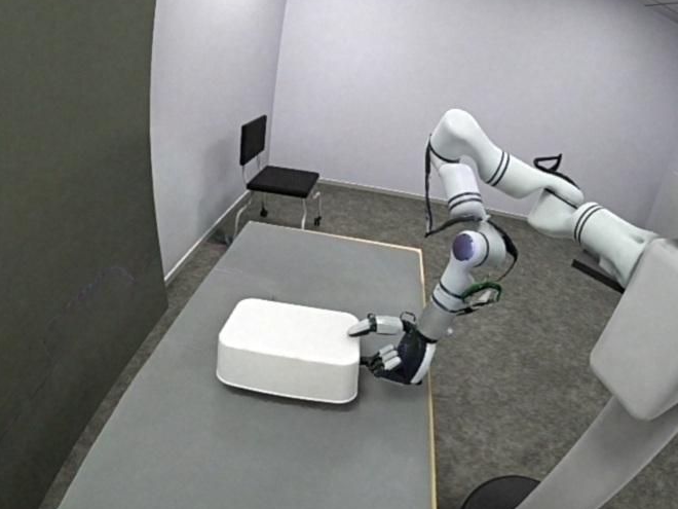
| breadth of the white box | 0.25 meters. |
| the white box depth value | 0.64 meters. |
